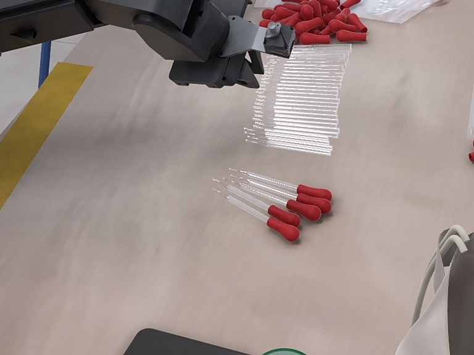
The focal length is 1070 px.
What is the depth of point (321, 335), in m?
0.95
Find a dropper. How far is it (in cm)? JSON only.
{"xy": [279, 183], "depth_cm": 111.3}
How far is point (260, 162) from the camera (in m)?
1.16
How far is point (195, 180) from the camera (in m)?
1.13
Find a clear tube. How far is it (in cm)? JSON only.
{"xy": [292, 79], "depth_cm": 127.3}
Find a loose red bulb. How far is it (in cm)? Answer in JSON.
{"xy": [303, 28], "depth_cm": 134.1}
